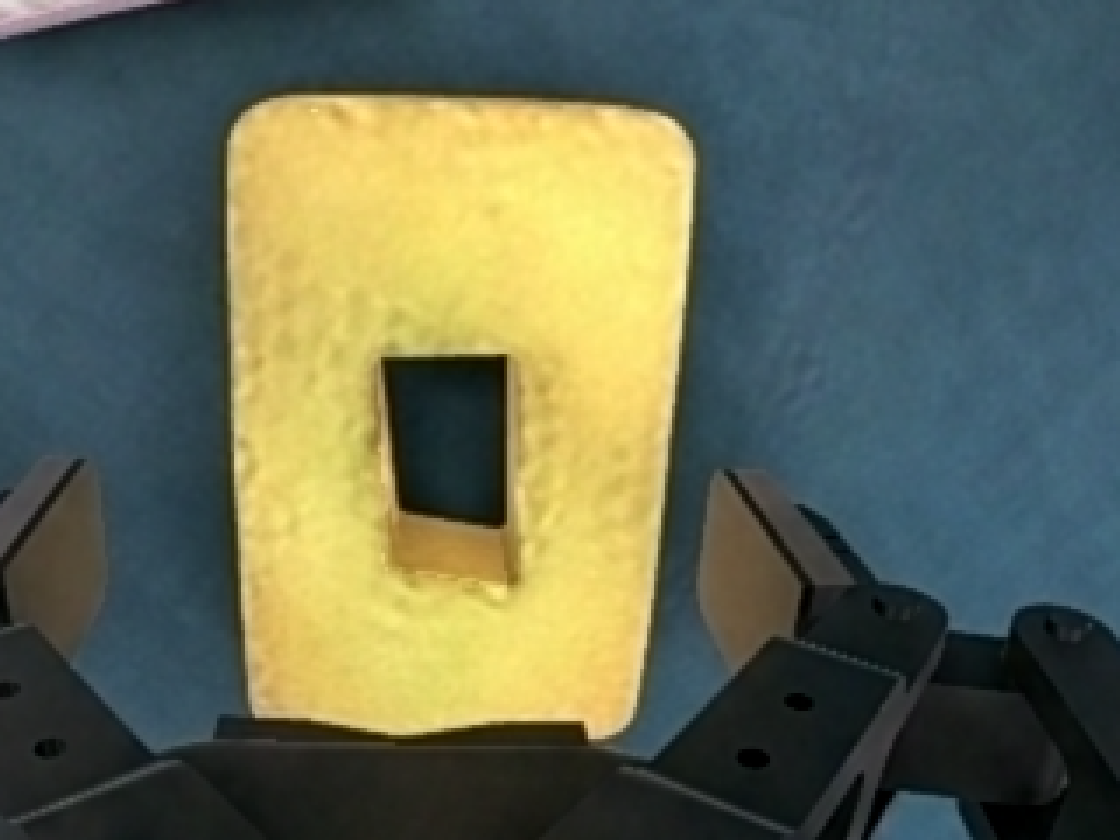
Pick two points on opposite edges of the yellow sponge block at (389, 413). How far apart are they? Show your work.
Physical span ≈ 6.9 cm
Opposite edges: (231, 411), (671, 419)
Span in pixels = √((671 − 231)² + (419 − 411)²) = 440 px
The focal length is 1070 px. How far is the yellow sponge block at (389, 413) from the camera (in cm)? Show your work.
Depth = focal length × physical span / span in pixels = 1070 × 6.9 / 440 = 16.8 cm
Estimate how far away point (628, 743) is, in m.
0.216
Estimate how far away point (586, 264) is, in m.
0.159
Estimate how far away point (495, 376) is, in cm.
19.1
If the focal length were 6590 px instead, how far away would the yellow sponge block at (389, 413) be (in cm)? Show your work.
Depth = focal length × physical span / span in pixels = 6590 × 6.9 / 440 = 103.3 cm
